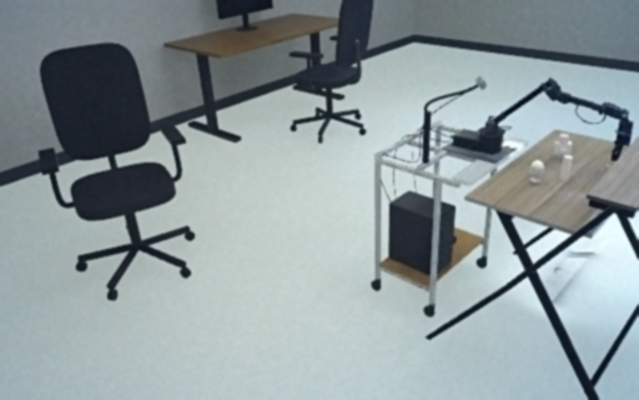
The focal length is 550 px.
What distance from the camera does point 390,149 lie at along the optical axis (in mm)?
2357

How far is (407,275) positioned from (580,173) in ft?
2.76

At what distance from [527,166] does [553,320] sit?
0.60 meters

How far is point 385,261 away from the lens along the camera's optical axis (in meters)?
2.58

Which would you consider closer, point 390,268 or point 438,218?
point 438,218

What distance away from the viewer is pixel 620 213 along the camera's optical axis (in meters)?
1.60

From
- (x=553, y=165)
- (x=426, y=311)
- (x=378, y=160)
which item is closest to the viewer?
(x=553, y=165)

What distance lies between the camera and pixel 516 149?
227.7 cm

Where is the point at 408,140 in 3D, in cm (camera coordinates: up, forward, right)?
(26.6, 245.8, 40.0)

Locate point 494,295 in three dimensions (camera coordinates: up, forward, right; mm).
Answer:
(-350, 2011, 643)

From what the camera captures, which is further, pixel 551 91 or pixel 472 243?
pixel 472 243

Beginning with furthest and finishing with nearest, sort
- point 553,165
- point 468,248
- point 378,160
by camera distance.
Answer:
point 468,248
point 378,160
point 553,165

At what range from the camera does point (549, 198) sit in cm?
191.4

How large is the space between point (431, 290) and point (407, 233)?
27.1cm

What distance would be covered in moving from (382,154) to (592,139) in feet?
2.95

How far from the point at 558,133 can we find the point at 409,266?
884mm

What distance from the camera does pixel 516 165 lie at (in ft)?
7.07

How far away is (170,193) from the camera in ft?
8.79

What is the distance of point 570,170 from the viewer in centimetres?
209.3

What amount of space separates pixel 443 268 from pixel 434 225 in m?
0.33

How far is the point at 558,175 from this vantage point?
6.764ft

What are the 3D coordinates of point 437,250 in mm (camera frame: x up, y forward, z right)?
(-212, 2299, 495)
